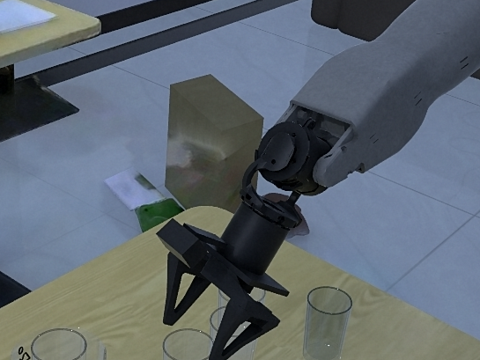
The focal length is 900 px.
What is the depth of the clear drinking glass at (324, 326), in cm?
100.7
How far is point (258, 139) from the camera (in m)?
2.555
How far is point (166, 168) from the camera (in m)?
2.808
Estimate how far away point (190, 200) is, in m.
2.688
